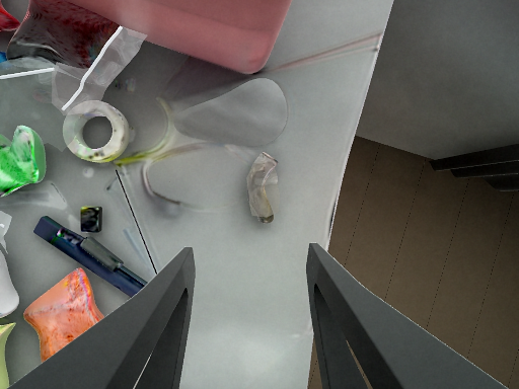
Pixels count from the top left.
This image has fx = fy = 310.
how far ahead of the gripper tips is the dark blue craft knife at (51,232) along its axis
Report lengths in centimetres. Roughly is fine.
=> ~8 cm
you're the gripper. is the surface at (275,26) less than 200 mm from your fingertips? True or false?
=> true
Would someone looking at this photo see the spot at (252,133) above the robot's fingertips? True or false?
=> true
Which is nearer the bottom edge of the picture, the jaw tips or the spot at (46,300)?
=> the spot at (46,300)
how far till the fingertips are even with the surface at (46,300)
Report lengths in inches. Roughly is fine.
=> ~2 in
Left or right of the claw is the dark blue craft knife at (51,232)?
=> left
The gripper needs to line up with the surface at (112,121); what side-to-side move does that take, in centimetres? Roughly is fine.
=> left by 9 cm
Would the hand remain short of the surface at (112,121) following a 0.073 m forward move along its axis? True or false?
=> true
